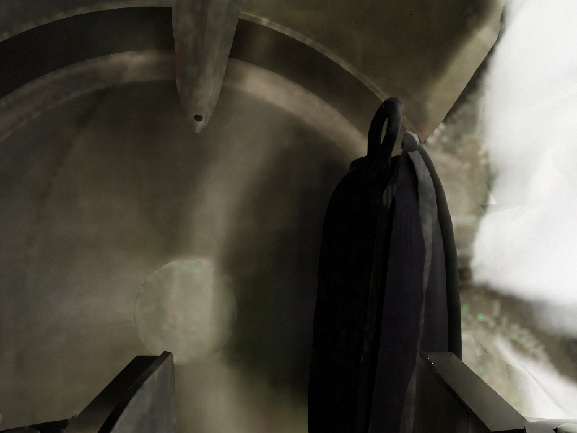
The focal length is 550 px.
Question: Determine the additional camera distance of point <472, 259> over point <405, 233>. Answer in millimetres.
Answer: 31 mm

Question: how far away is point <569, 295> from point <148, 360>
Answer in millimetres.
Answer: 144 mm

Question: Tell me the distance between the camera and point <430, 185>. Answer in millimetres.
Answer: 202 mm

Question: Point <569, 295> or point <347, 186>: which one is nearer the camera?
Answer: point <569, 295>

Question: Estimate depth: point <148, 360>. Answer in millimetres.
Answer: 101 mm

Question: How much distance separates the camera from point <155, 305> in millimetres?
Answer: 411 mm

Question: Please determine how far apart point <472, 259> and point <347, 186> are. Answer in millimetres.
Answer: 62 mm

Question: Distance between point <405, 233> and point <430, 185> please
Answer in millimetres.
Answer: 21 mm

